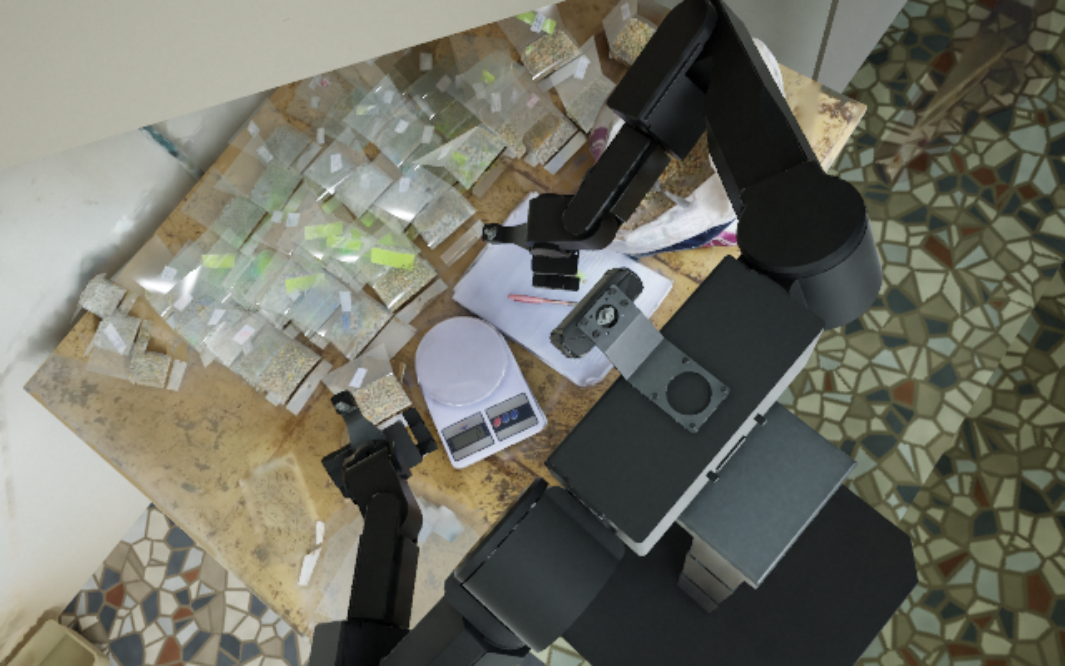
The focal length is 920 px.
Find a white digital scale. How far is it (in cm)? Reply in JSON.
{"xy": [496, 395], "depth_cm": 145.6}
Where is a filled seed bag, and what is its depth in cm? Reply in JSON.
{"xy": [273, 362], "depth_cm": 151.6}
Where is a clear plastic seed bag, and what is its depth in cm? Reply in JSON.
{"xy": [426, 198], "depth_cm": 156.2}
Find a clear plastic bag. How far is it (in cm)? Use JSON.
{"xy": [395, 124], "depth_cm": 156.3}
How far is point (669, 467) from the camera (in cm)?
79.6
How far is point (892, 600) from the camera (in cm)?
177.7
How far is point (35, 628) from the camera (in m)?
2.19
